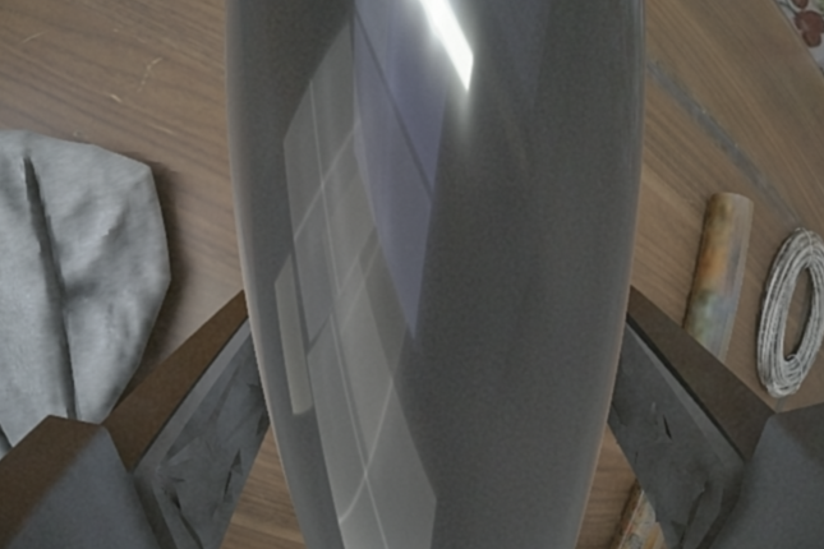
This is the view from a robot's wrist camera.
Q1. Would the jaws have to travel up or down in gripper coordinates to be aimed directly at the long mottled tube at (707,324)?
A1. down

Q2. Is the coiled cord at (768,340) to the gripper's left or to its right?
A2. right

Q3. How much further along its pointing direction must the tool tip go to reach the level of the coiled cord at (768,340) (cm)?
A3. 23.8 centimeters

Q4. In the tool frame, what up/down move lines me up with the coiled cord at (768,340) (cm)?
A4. 14.5 centimeters down

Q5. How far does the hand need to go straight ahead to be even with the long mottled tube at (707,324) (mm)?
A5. 196 millimeters

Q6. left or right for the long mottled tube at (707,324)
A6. right

